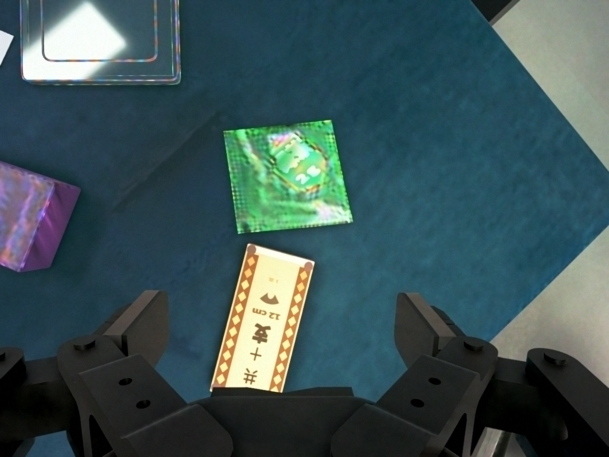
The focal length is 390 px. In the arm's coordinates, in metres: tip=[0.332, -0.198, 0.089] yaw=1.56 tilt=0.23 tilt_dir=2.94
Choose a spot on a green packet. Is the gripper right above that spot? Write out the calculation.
Green packet: pixel (290, 161)
Spot straight below the gripper: (275, 269)
Gap right in the image ≈ 0.012 m
Gap up in the image ≈ 0.090 m
Image right, in the arm's axes = (cos(yaw), sin(yaw)) = (cos(1.56), sin(1.56)) = (0.011, 1.000)
Image up, in the arm's axes = (-sin(yaw), cos(yaw)) = (-1.000, 0.011)
Move = gap right × image right + gap up × image up = 0.012 × (0.011, 1.000) + 0.090 × (-1.000, 0.011) = (-0.090, 0.013) m
Target = tip + move = (0.332, -0.198) + (-0.090, 0.013) = (0.242, -0.185) m
Distance to move = √((-0.090)² + 0.013²) = 0.091 m
Lined up (within 0.02 m)? 0.091 ≥ 0.02, so no
